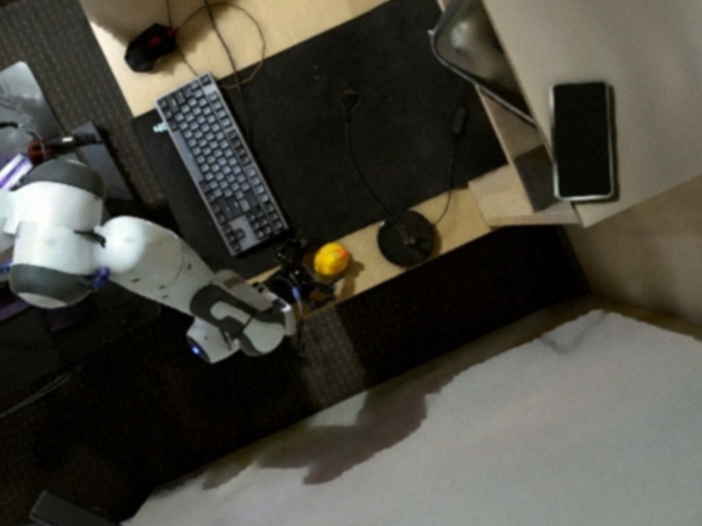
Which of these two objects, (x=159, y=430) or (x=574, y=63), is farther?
(x=159, y=430)

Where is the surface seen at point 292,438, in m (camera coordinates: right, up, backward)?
(-0.163, -0.489, -2.417)

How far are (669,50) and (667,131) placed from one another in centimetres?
9.7

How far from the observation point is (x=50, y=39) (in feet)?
8.43

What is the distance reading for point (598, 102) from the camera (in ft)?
3.46

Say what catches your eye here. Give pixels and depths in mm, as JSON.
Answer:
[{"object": "phone", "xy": [586, 108], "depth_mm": 1055}, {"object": "black gooseneck desk lamp", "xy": [397, 232], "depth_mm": 1808}]

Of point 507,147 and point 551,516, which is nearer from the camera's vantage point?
point 551,516

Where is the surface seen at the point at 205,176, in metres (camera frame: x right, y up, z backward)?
(-0.297, 0.177, -1.794)

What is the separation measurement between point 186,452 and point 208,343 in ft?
3.69

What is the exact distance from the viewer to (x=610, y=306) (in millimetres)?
2217

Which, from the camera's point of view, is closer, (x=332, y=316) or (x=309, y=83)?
(x=309, y=83)

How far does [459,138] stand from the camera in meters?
1.80

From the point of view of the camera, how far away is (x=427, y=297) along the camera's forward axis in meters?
2.60

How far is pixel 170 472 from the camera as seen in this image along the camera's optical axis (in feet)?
8.60

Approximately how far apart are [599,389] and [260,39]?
97.3 cm

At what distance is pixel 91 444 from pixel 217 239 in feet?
3.64

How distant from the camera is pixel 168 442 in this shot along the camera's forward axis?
2619mm

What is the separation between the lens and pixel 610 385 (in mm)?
1595
